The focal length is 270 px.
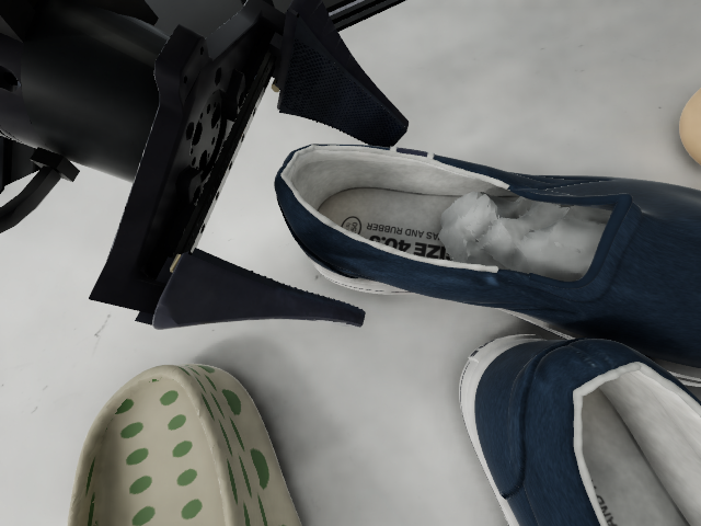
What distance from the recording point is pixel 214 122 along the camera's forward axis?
11.8 centimetres

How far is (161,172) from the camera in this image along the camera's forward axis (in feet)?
0.274

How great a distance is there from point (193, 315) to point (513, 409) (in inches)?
4.11

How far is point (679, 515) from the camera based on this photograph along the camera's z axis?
0.102 m

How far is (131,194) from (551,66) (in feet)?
0.955

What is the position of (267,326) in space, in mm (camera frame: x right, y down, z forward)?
(-54, 41, 172)

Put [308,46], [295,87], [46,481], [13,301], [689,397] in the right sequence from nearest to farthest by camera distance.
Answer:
[689,397] < [308,46] < [295,87] < [46,481] < [13,301]

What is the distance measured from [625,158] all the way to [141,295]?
0.903ft

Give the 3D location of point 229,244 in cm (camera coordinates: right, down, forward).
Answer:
(-9.0, -1.3, 19.7)

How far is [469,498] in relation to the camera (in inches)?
5.06

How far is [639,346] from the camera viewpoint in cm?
9.9

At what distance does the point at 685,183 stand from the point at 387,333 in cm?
20.5

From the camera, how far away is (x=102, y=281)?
0.082 m

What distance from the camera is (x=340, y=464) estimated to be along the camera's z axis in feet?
0.463

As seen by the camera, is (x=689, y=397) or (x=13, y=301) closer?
(x=689, y=397)

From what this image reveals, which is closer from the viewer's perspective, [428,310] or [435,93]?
[428,310]

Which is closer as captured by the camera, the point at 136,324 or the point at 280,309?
the point at 280,309

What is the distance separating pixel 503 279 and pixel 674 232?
0.045 meters

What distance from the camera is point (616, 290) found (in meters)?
0.088

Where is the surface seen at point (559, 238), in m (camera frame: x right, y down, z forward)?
(0.087, -0.010, 0.111)

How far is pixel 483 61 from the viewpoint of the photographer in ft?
0.723

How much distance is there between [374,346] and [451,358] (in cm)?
4.4

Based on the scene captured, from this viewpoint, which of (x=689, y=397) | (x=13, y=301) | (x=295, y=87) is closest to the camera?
(x=689, y=397)
